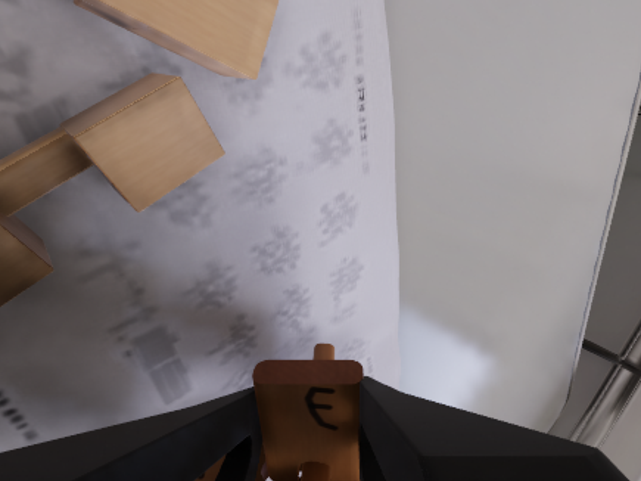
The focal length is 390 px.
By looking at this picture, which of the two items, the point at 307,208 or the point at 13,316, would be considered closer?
the point at 13,316

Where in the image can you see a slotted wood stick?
(320, 477)

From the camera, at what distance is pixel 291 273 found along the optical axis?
152 millimetres

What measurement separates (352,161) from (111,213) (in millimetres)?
84

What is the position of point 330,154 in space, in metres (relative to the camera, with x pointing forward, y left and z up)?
(0.144, -0.004, 0.031)

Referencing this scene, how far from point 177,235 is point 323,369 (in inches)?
2.34

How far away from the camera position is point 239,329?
14.6 cm

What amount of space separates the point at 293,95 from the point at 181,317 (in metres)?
0.080

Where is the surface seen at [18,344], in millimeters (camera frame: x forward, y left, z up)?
(104, 77, -27)

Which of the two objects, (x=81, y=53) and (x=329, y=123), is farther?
(x=329, y=123)

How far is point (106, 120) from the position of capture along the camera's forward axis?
0.271 feet

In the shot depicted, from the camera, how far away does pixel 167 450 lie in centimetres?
5.5

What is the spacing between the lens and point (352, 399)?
0.095 m

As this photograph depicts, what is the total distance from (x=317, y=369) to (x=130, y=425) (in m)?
0.047

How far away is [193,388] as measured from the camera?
0.142 meters

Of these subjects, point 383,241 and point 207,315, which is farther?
point 383,241

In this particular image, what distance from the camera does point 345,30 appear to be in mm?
130

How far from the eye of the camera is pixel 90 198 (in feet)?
0.339
